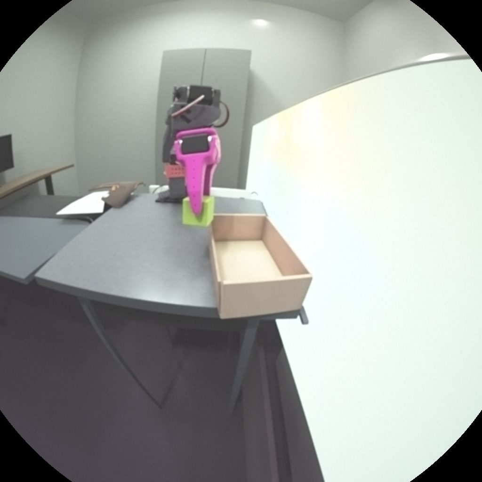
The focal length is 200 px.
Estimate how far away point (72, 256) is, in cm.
25.6
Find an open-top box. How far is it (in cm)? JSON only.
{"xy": [258, 287], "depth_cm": 19.1}
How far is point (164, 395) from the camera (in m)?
0.647
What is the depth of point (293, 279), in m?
0.196
